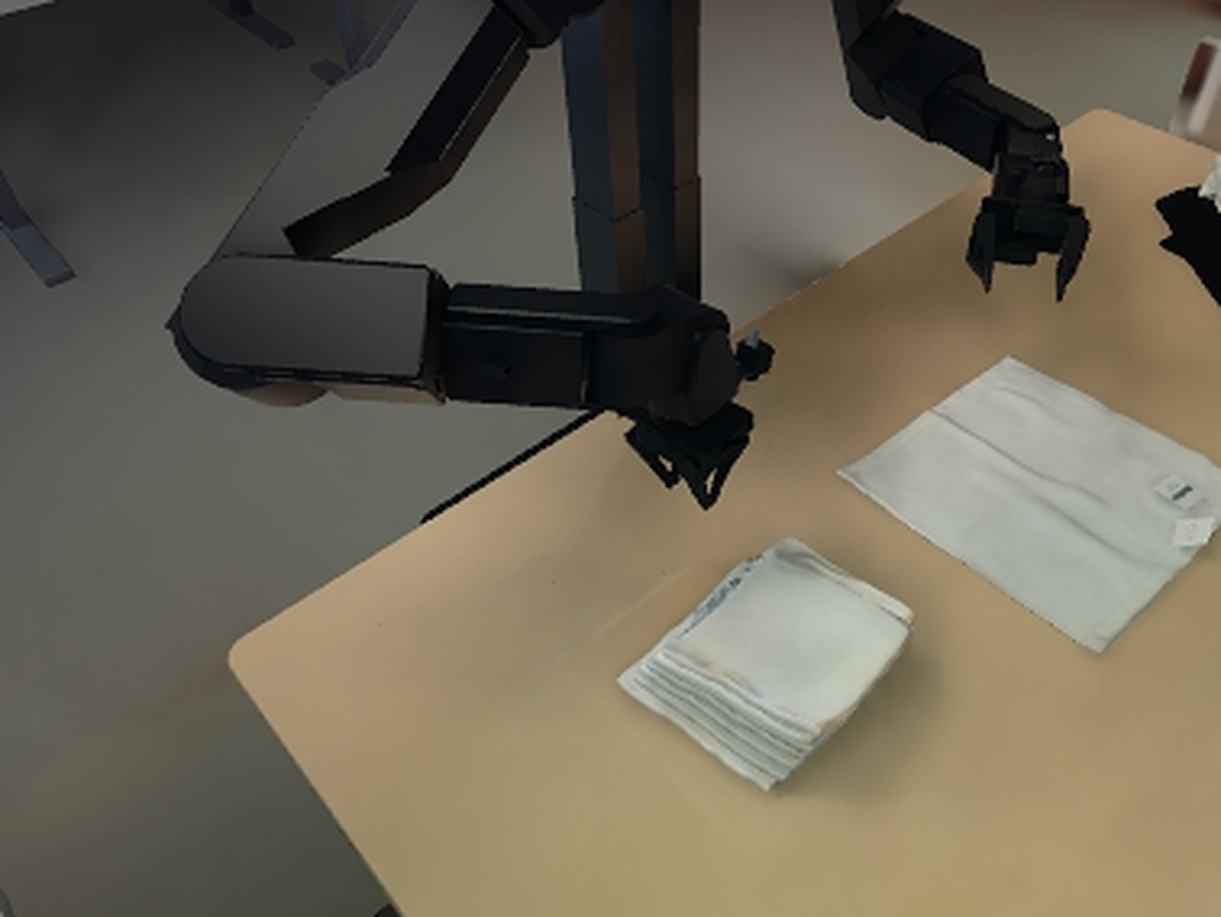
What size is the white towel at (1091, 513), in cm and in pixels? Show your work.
Real span ≈ 29.9 cm
Opposite edges: (937, 406), (1178, 574)
Span in pixels = sqrt((1178 - 937)^2 + (574 - 406)^2) = 294 px
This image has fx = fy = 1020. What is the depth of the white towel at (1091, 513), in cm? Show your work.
Depth = focal length * real span / span in pixels = 1020 * 29.9 / 294 = 103.7 cm
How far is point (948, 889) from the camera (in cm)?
76.9
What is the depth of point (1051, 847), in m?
0.792
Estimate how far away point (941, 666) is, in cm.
90.9
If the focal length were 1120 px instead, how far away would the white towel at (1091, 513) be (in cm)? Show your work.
Depth = focal length * real span / span in pixels = 1120 * 29.9 / 294 = 113.9 cm
